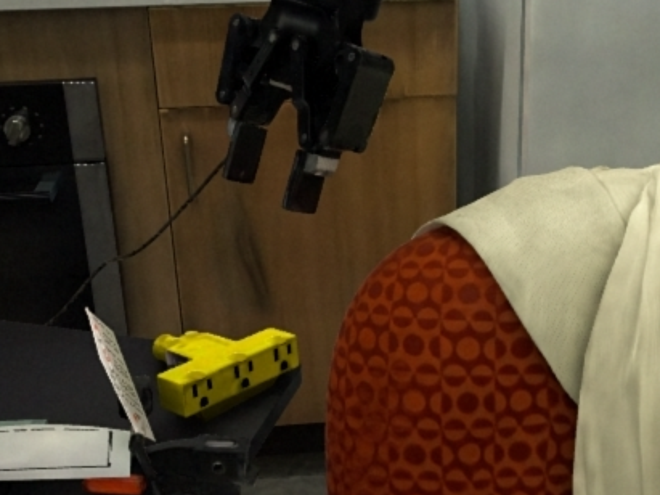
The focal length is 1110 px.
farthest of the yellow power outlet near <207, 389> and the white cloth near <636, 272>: the yellow power outlet
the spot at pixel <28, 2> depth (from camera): 62.6 inches
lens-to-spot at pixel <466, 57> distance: 80.2 inches
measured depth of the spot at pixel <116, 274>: 69.5 inches
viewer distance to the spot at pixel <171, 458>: 28.4 inches
